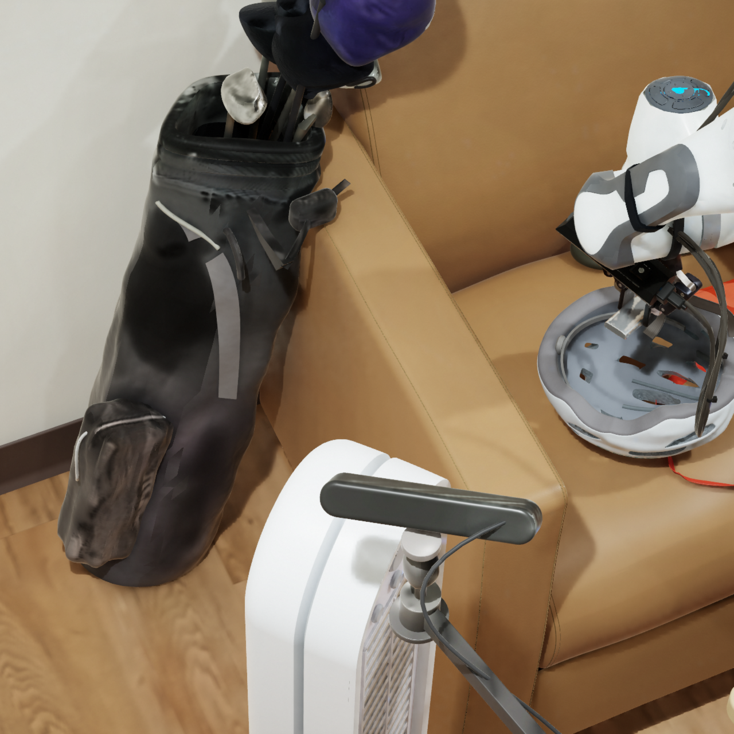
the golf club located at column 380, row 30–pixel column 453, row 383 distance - 0.40 m
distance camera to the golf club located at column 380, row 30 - 2.30 m
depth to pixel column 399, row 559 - 1.88 m
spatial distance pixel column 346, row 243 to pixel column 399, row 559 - 0.69 m
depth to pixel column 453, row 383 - 2.36 m
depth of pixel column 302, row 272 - 2.63 m
